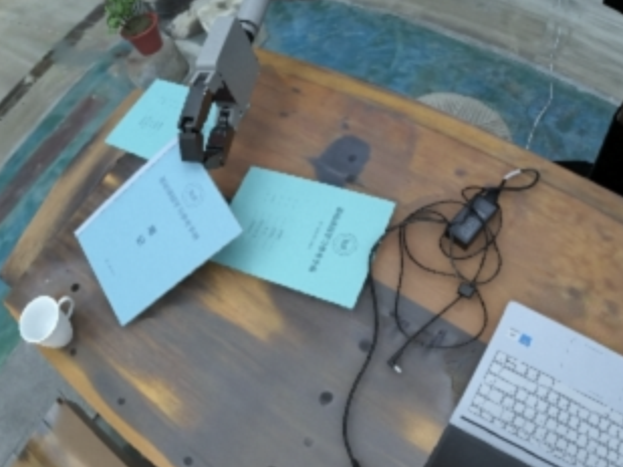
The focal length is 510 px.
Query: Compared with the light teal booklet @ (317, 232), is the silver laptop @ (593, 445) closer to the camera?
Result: Yes.
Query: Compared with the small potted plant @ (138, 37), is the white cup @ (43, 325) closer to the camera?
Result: Yes.
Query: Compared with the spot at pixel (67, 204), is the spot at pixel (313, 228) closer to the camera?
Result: Yes.
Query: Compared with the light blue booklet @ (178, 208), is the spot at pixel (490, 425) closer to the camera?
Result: Yes.
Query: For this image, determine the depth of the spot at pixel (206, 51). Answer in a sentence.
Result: That's 83.0 centimeters.
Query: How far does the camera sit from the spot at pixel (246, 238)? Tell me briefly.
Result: Roughly 91.0 centimeters from the viewpoint.
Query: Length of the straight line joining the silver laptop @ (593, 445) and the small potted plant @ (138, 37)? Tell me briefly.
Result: approx 199.3 centimeters
